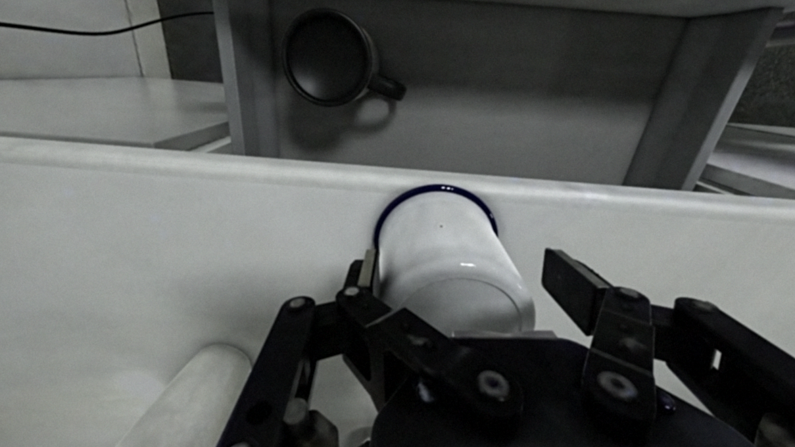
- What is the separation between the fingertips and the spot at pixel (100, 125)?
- 388 millimetres
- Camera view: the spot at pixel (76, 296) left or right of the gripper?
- left
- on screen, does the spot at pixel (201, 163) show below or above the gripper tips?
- above
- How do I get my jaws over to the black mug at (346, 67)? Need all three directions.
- 86 millimetres left, 128 millimetres up, 142 millimetres forward
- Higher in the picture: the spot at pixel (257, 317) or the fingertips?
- the fingertips
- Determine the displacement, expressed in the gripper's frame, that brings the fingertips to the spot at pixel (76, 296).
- 311 millimetres left, 73 millimetres down, 58 millimetres forward
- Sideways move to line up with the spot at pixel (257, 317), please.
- 156 millimetres left
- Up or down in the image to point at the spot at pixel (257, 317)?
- down
